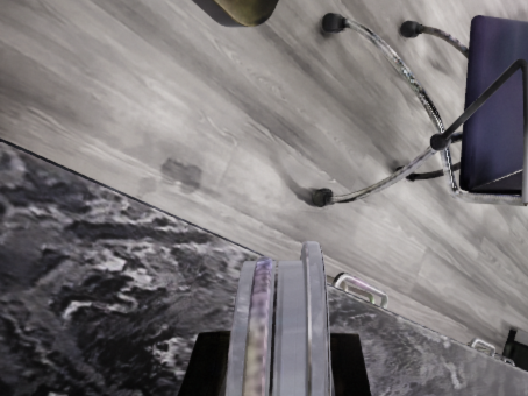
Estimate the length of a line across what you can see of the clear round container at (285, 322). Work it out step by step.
Physical size: about 1.9 cm
Endpoints: (231, 322), (329, 322)
Size in the image = 329 - 231 = 98 px
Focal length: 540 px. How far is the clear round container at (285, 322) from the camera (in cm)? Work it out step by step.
Distance from the camera = focal length * physical size / size in the image = 540 * 1.9 / 98 = 10.5 cm
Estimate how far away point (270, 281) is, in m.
0.11
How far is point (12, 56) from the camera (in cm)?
95.4
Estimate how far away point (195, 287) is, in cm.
21.0
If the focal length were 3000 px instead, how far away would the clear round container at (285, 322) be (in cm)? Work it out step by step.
Distance from the camera = focal length * physical size / size in the image = 3000 * 1.9 / 98 = 58.2 cm
